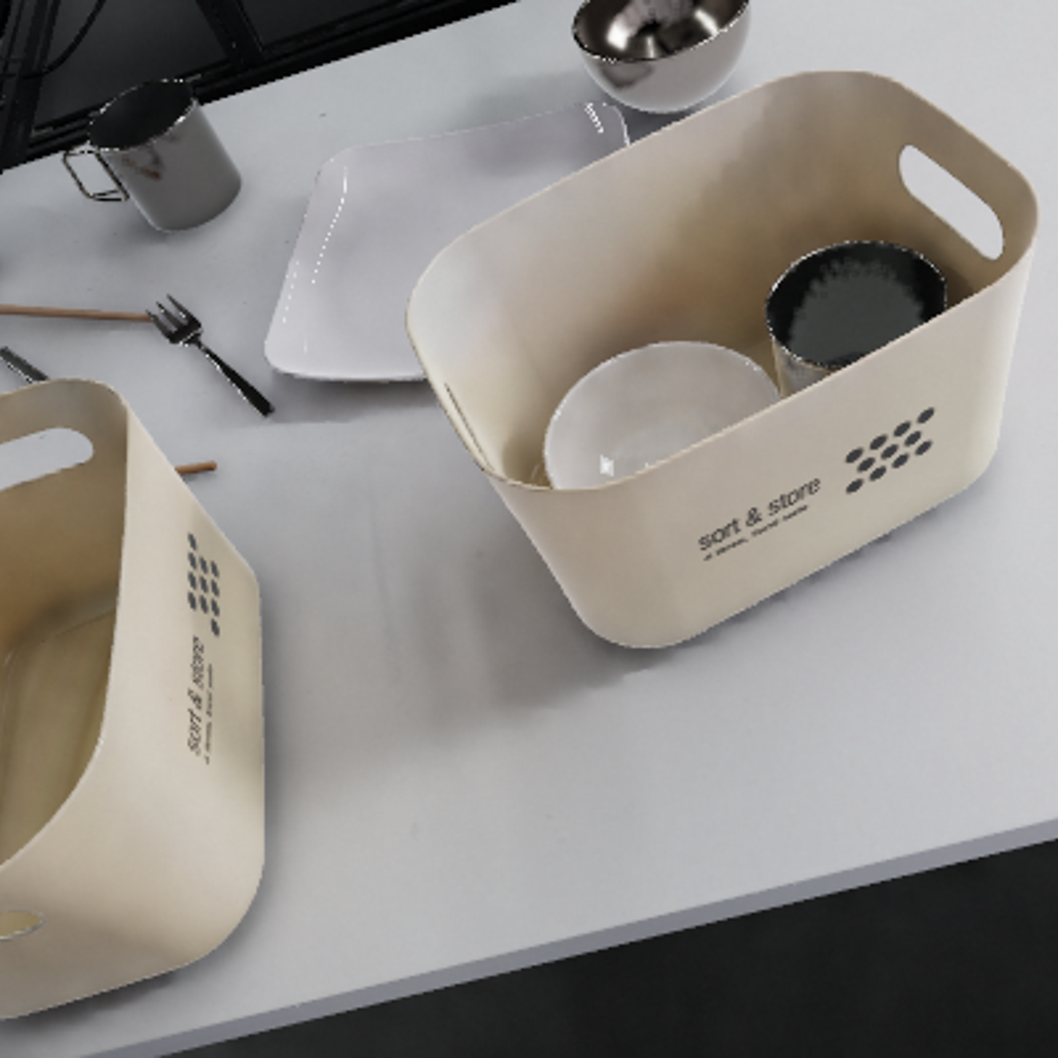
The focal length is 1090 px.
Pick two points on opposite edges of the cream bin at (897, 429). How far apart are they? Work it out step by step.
Actual size ≈ 28.5 cm
Opposite edges: (491, 481), (1033, 189)
Size in the image = √((1033 - 491)² + (481 - 189)²) = 616 px
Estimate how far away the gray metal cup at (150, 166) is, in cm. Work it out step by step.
Actual size ≈ 10.6 cm
Opposite edges: (113, 100), (186, 229)
Size in the image = √((186 - 113)² + (229 - 100)²) = 148 px
Distance from the camera = focal length × actual size / size in the image = 1090 × 10.6 / 148 = 78.1 cm
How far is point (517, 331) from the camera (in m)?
0.542
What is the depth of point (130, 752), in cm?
39.9
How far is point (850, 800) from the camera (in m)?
0.455
